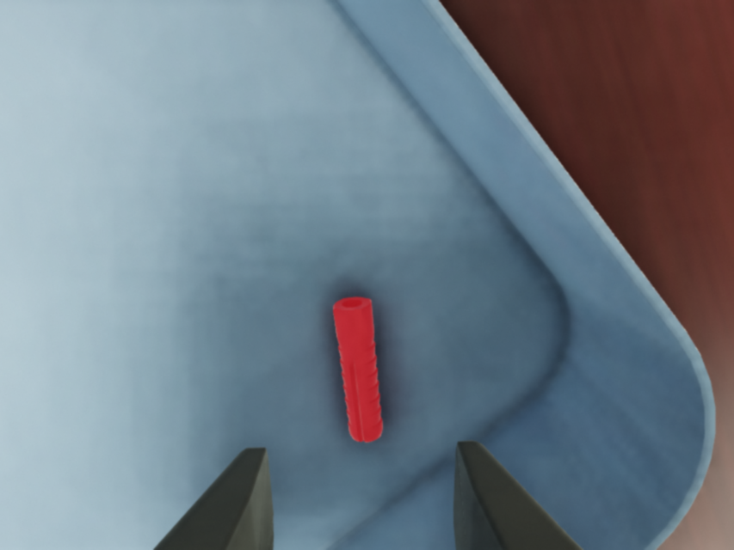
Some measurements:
Input: Camera-to-point (x=124, y=254) range?
Options: 26.5 cm | 7.3 cm | 50.4 cm | 13.9 cm
Output: 13.9 cm
Input: How far off is the red wall anchor at (x=349, y=326) from whoever took this picture?
Options: 3.3 cm | 13.9 cm | 5.4 cm | 8.6 cm
Output: 13.9 cm
Input: Depth reading at point (x=59, y=210)?
Options: 5.6 cm | 21.1 cm | 8.8 cm | 13.6 cm
Output: 13.6 cm
Input: Need depth of point (x=41, y=339) from the camera.
Options: 6.0 cm | 14.3 cm | 22.0 cm | 9.2 cm
Output: 14.3 cm
Input: does point (x=65, y=102) exceed 9.1 cm in distance from the camera
Options: No | Yes
Output: Yes
Input: Depth reading at point (x=7, y=201)?
Options: 3.3 cm | 13.5 cm | 8.4 cm | 5.2 cm
Output: 13.5 cm
Input: Tell me the distance from the camera to point (x=644, y=108).
Options: 30.3 cm | 65.8 cm | 6.4 cm | 13.9 cm
Output: 13.9 cm
